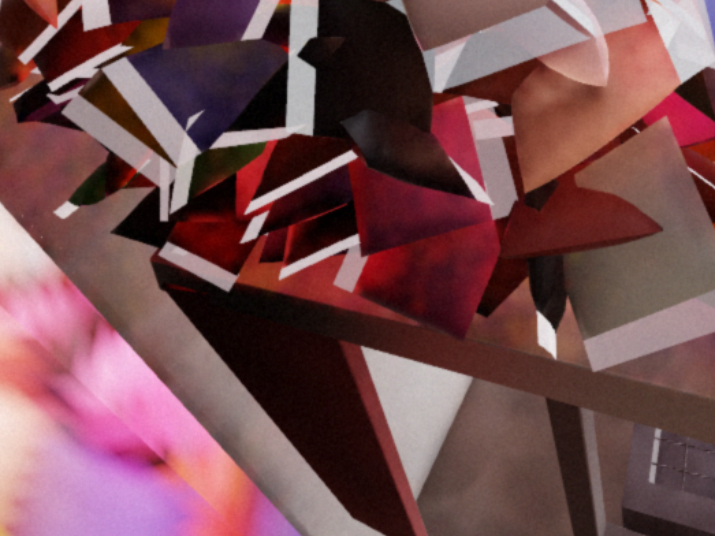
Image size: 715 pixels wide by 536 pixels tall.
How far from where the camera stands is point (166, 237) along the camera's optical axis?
37.2 cm

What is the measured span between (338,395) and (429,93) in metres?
0.24

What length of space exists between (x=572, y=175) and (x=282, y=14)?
0.12 meters

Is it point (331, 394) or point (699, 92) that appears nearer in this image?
point (699, 92)

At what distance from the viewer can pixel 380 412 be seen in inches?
17.32

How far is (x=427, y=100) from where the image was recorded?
237 millimetres

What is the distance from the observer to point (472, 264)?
265 mm

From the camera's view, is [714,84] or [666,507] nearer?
[714,84]

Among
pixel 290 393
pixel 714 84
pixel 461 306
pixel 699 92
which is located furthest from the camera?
pixel 290 393

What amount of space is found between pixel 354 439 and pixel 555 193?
0.30 metres

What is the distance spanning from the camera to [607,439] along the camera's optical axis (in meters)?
1.02

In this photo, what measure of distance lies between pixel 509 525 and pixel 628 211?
878 millimetres

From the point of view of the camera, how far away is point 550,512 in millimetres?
973

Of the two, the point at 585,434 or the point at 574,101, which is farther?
the point at 585,434

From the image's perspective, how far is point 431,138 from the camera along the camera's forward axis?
241mm

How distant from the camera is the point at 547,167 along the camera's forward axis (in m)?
0.21

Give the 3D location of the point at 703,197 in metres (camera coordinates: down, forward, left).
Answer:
(-0.025, 0.230, -0.120)

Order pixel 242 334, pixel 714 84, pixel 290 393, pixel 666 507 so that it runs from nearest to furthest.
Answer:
pixel 714 84 < pixel 242 334 < pixel 290 393 < pixel 666 507

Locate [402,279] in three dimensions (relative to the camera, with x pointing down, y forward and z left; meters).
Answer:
(0.005, 0.276, -0.019)

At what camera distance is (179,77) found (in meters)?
0.25

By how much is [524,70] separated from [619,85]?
0.202 feet

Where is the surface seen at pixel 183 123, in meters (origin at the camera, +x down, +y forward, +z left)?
(-0.057, 0.249, 0.069)

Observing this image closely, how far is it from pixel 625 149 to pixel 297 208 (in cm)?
14.1
